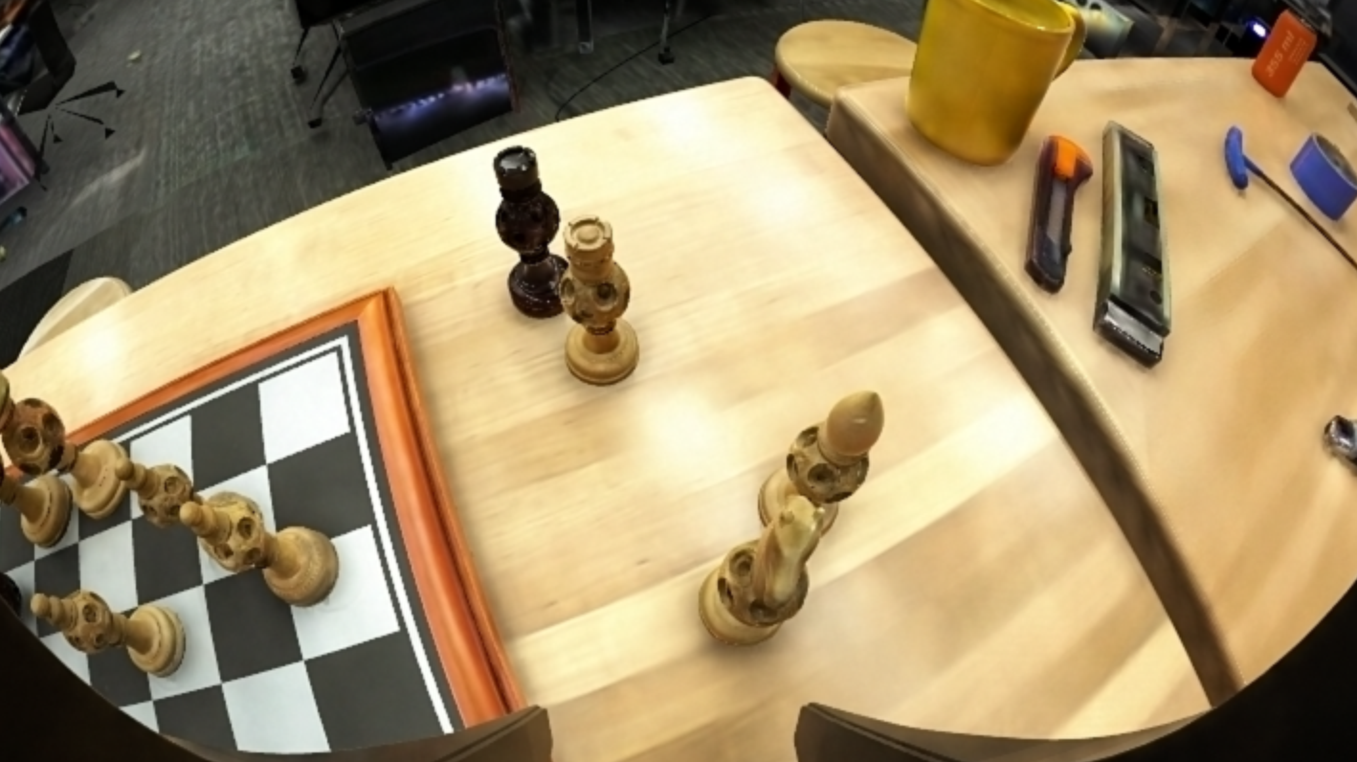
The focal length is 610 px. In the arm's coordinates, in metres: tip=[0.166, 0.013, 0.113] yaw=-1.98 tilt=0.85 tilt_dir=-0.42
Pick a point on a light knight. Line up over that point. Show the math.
Light knight: at (756, 596)
Going straight down, the gripper lands at: (665, 710)
Offset right in the picture ~ 0.022 m
Offset up in the picture ~ 0.031 m
Picture right, in the arm's axes = (cos(yaw), sin(yaw)) = (cos(-1.98), sin(-1.98)) = (-0.398, -0.917)
Picture up, in the arm's axes = (-sin(yaw), cos(yaw)) = (0.917, -0.398)
Move = offset right * picture right + offset up * picture up = 0.022 * (-0.398, -0.917) + 0.031 * (0.917, -0.398) = (0.020, -0.033) m
Target = tip + move = (0.166, 0.013) + (0.020, -0.033) = (0.186, -0.020) m
Length of the move = sqrt(0.020**2 + (-0.033)**2) = 0.039 m
Lined up before moving (within 0.02 m)? 0.039 >= 0.02, so no
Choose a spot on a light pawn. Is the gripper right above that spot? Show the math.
Light pawn: at (98, 628)
Going straight down, the gripper lands at: (665, 710)
Offset right in the picture ~ -0.183 m
Offset up in the picture ~ -0.004 m
Picture right, in the arm's axes = (cos(yaw), sin(yaw)) = (cos(-1.98), sin(-1.98)) = (-0.398, -0.917)
Picture up, in the arm's axes = (-sin(yaw), cos(yaw)) = (0.917, -0.398)
Move = offset right * picture right + offset up * picture up = -0.183 * (-0.398, -0.917) + (-0.004) * (0.917, -0.398) = (0.069, 0.169) m
Target = tip + move = (0.166, 0.013) + (0.069, 0.169) = (0.235, 0.182) m
Length of the move = sqrt(0.069**2 + 0.169**2) = 0.183 m
Lined up (within 0.02 m)? 0.183 >= 0.02, so no
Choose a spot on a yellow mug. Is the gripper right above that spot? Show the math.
Yellow mug: at (1000, 83)
Going straight down, the gripper lands at: (665, 710)
Offset right in the picture ~ 0.183 m
Offset up in the picture ~ 0.271 m
Picture right, in the arm's axes = (cos(yaw), sin(yaw)) = (cos(-1.98), sin(-1.98)) = (-0.398, -0.917)
Picture up, in the arm's axes = (-sin(yaw), cos(yaw)) = (0.917, -0.398)
Move = offset right * picture right + offset up * picture up = 0.183 * (-0.398, -0.917) + 0.271 * (0.917, -0.398) = (0.176, -0.276) m
Target = tip + move = (0.166, 0.013) + (0.176, -0.276) = (0.342, -0.263) m
Length of the move = sqrt(0.176**2 + (-0.276)**2) = 0.327 m
Lined up (within 0.02 m)? 0.327 >= 0.02, so no
